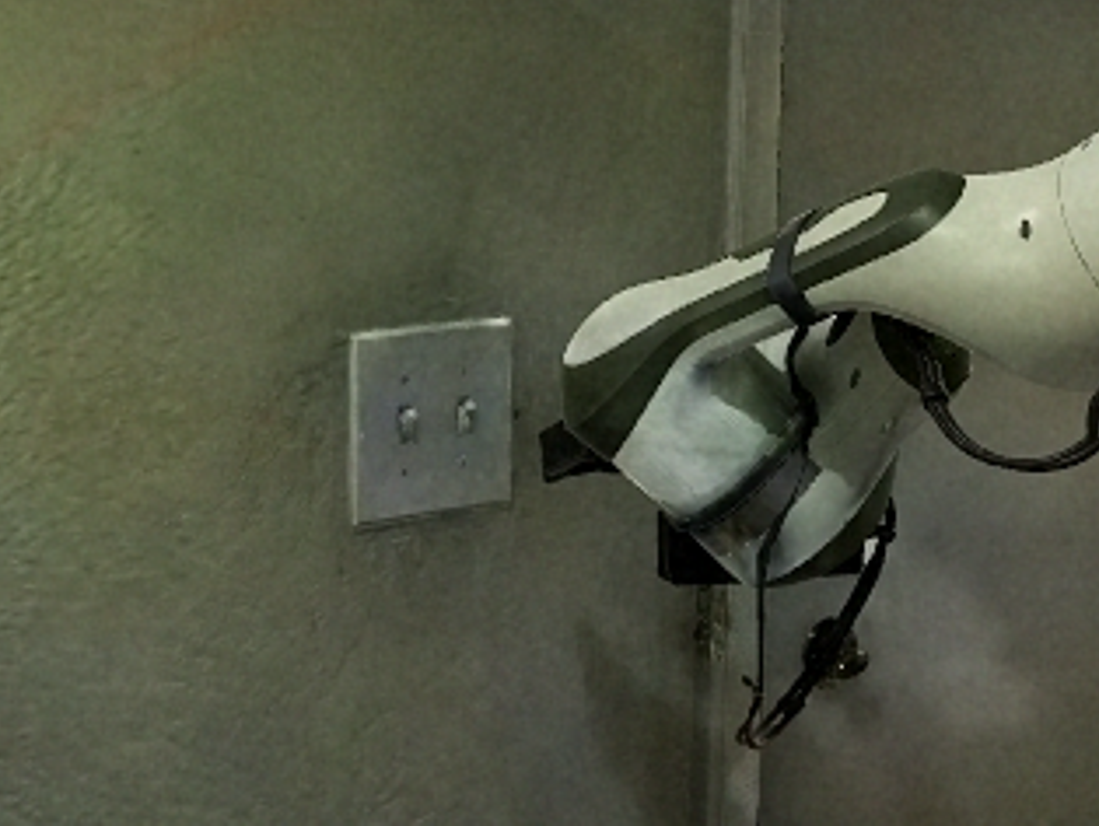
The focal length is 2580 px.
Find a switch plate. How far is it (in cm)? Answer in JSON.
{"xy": [449, 484], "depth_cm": 168.6}
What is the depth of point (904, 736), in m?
1.983
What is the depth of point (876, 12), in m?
1.859
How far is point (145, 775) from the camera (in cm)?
158.1
